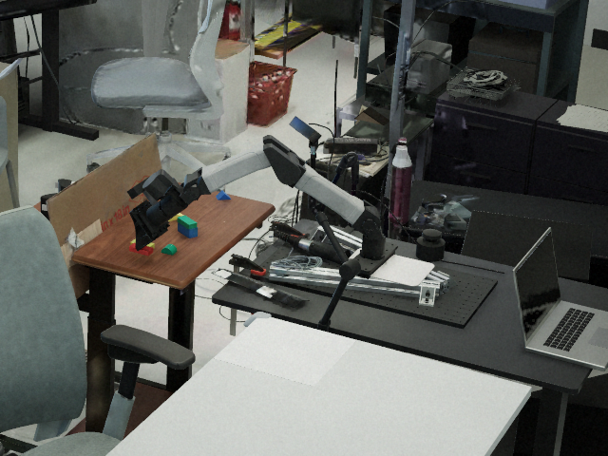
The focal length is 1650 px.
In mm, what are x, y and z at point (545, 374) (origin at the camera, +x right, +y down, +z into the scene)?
(597, 362, 4068)

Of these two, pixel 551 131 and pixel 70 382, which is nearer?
pixel 70 382

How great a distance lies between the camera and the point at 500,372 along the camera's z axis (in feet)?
13.373

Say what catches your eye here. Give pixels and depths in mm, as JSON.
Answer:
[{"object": "flat black strip", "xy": [256, 287], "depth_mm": 4387}, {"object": "laptop", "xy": [576, 343], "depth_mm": 4197}]

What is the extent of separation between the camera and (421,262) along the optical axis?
4.490 meters

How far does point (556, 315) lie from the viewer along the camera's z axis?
14.221ft

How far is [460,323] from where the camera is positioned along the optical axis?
168.01 inches

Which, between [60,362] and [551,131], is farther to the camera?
[551,131]

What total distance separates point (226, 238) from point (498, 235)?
2.940 ft

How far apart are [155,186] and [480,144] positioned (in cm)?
202.8

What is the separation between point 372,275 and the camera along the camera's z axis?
4.402 metres

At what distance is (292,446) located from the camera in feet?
11.563

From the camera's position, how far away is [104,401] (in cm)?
468.3

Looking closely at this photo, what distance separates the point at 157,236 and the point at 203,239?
247 mm

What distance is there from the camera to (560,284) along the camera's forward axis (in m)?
4.545

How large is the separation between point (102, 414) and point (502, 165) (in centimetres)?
201.9

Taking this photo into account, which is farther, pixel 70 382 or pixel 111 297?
pixel 111 297

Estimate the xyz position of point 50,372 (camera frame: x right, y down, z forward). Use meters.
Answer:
(-0.617, 0.353, 4.015)
